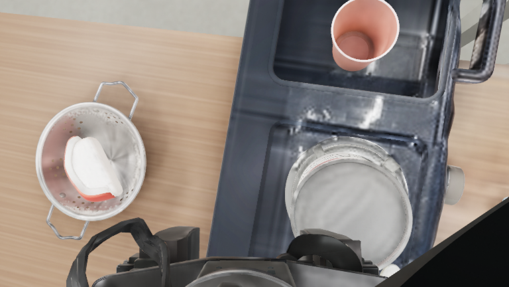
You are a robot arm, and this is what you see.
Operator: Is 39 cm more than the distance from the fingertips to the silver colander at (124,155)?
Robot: Yes
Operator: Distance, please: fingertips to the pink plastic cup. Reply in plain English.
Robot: It measures 18.9 cm.
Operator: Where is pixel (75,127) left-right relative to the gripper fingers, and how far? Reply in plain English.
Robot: Just about 15.5 cm to the left.
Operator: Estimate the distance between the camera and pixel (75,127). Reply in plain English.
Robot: Around 30.7 cm.
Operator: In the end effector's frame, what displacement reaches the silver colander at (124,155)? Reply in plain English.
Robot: Shift 11.5 cm to the left, 5.6 cm up and 13.1 cm forward.
